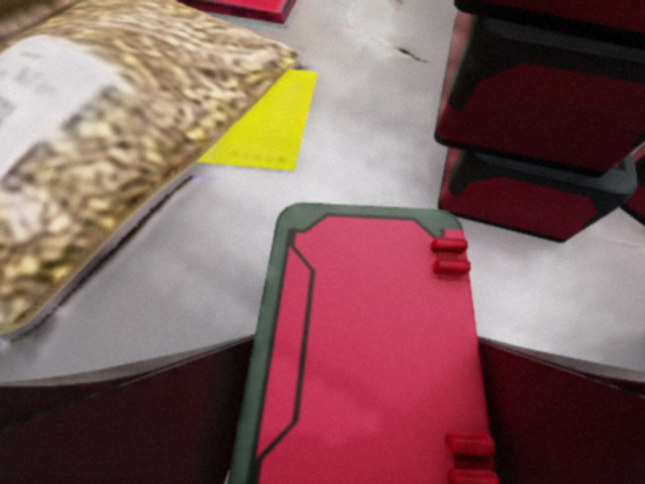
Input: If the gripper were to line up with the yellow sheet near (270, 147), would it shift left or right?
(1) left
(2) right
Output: 1
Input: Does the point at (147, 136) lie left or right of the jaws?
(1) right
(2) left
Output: 2
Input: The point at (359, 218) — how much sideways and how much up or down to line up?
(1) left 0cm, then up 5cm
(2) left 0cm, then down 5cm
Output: 1
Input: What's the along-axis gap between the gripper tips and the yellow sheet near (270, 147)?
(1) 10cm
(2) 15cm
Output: 1
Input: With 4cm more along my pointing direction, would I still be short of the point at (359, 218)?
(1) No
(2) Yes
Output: 1
